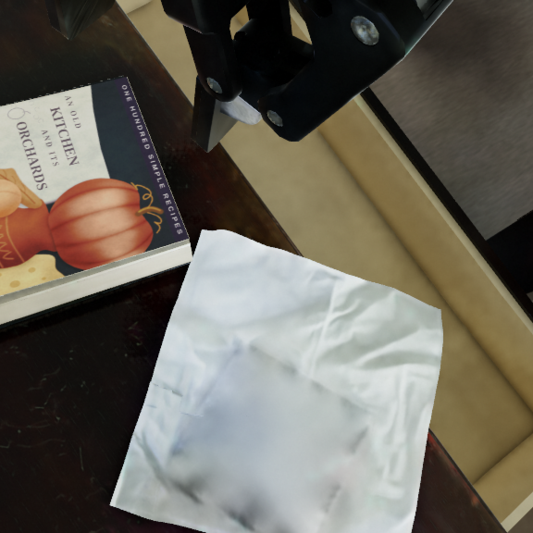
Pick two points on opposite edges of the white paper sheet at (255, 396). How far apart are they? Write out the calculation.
Physical span ≈ 20.9 cm
Edges: (156, 364), (424, 451)
Apparent span = √((424 - 156)² + (451 - 364)²) = 282 px
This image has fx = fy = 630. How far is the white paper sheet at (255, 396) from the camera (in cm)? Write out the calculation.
Distance = focal length · physical span / apparent span = 630 · 20.9 / 282 = 46.7 cm
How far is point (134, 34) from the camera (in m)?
0.506
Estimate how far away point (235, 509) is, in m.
0.443
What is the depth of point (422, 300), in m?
0.819
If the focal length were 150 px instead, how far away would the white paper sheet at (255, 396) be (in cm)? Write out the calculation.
Distance = focal length · physical span / apparent span = 150 · 20.9 / 282 = 11.1 cm
